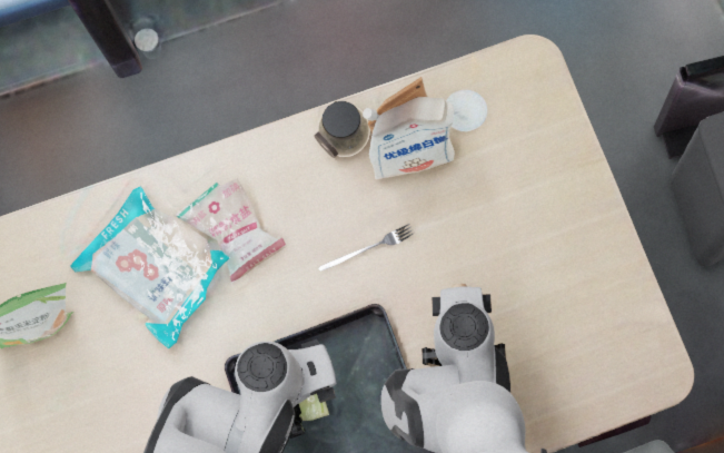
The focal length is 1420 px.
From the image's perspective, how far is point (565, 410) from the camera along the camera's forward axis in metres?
2.329

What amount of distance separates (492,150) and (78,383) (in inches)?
31.22

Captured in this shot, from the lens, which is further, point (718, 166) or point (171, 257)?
point (718, 166)

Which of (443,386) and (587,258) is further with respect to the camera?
(587,258)

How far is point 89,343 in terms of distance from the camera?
94.64 inches

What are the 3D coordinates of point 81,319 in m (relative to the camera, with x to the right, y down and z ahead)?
(-0.466, 0.155, 2.414)

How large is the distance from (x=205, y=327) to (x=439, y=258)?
40.8 cm

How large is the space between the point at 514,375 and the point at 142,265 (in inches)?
25.12

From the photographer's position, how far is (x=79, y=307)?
2.419 meters

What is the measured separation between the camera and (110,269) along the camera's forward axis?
7.845ft

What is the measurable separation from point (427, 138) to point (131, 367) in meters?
0.618

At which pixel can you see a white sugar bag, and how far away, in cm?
[417, 145], 233.4 cm

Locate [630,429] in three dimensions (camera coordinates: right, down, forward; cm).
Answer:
(44.4, 33.6, 235.0)

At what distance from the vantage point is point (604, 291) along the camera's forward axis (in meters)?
2.372

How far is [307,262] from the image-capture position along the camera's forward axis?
2.415 m

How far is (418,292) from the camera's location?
2391 mm

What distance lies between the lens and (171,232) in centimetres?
238.0

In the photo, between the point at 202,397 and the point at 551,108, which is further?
the point at 551,108
